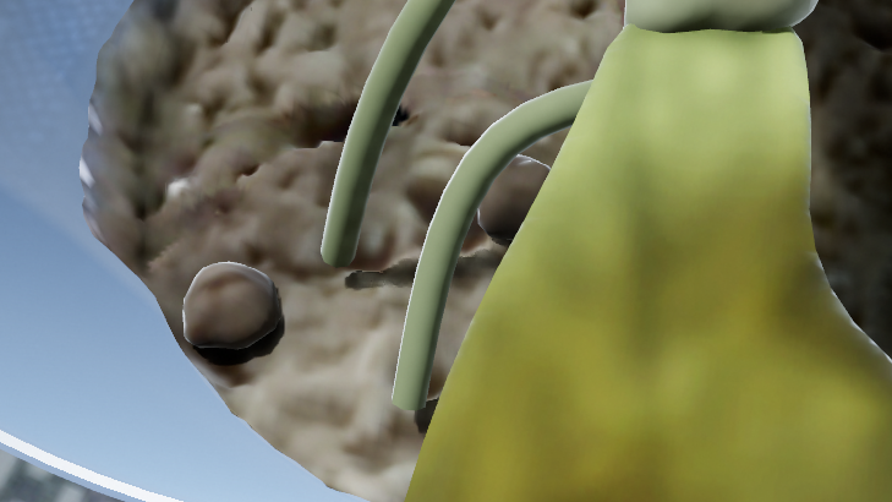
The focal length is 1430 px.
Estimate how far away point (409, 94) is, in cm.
21.6
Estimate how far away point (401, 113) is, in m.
0.22
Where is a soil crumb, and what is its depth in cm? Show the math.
Position in the image: (218, 299)
Edges: (183, 305), (278, 305)
Span in the image = 278 - 183 = 95 px
Actual span: about 1.3 cm
Depth = focal length * actual span / span in the image = 1430 * 1.3 / 95 = 19.6 cm
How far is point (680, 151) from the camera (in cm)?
13.1
